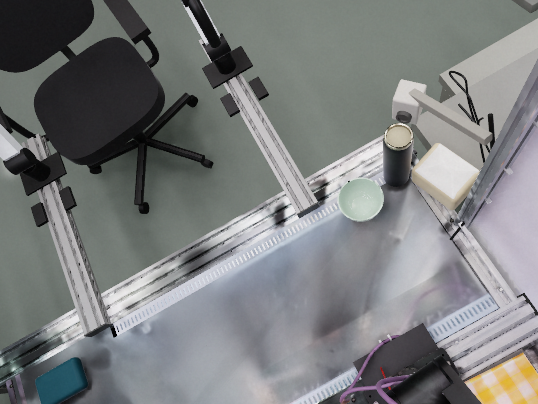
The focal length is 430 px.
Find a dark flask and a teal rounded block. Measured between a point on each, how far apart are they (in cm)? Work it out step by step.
Dark flask: pixel (399, 158), depth ≈ 92.4 cm
Teal rounded block: pixel (49, 393), depth ≈ 105.2 cm
Offset in the image plane ≈ 99.3 cm
Depth offset = 105.2 − 92.4 = 12.8 cm
Distance = √(offset in the image plane² + depth offset²) = √(99.3² + 12.8²) = 100.1 cm
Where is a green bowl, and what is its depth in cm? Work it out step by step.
Pixel: (360, 198)
Edge pixels: (345, 215), (376, 183)
Apparent size = √((376 − 345)² + (215 − 183)²) = 45 px
True size ≈ 10.9 cm
Depth = focal length × true size ÷ apparent size = 430 × 10.9 ÷ 45 = 104.2 cm
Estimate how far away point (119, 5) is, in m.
1.509
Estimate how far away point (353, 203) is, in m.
1.078
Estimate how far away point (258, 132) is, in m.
1.159
